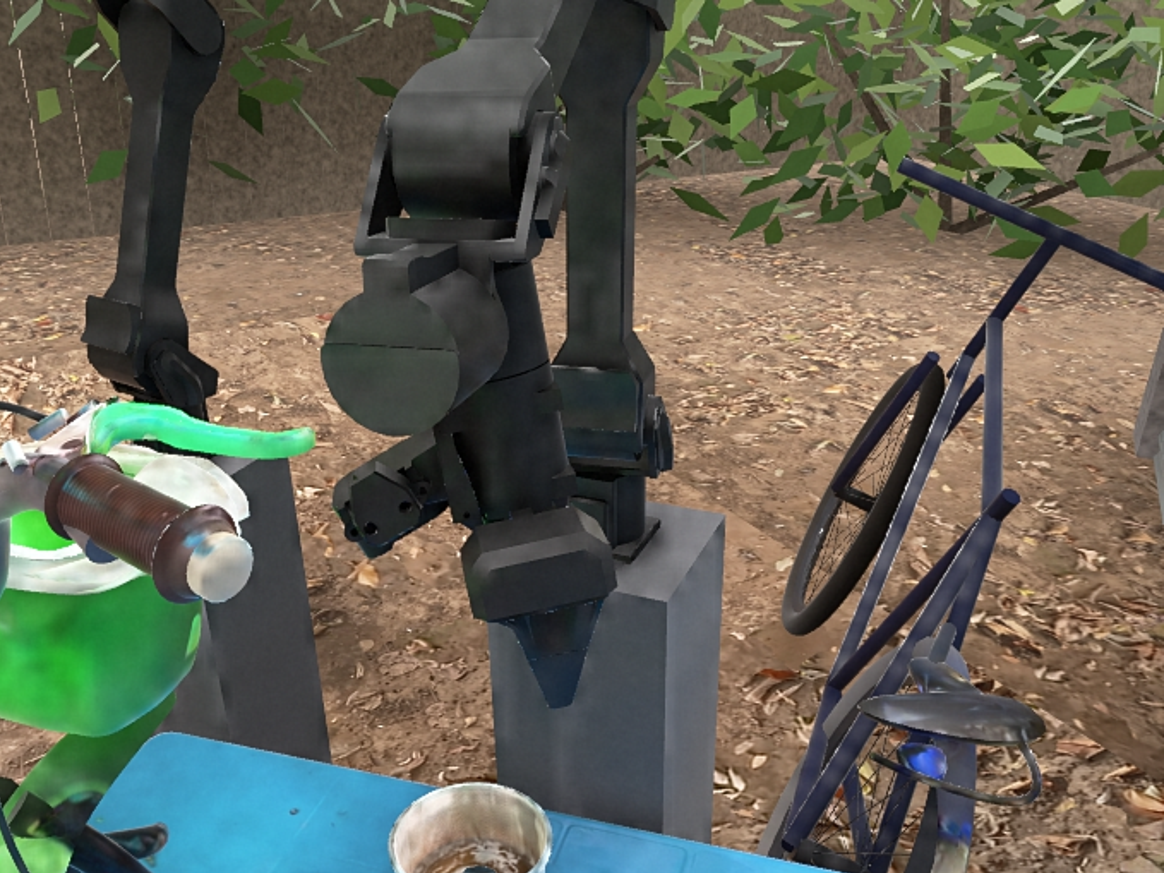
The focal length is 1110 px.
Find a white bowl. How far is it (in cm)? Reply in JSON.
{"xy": [415, 842], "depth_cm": 78.4}
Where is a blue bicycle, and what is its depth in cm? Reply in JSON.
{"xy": [847, 722], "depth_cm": 145.2}
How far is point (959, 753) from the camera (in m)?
1.073
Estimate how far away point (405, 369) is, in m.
0.417
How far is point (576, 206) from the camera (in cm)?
70.5
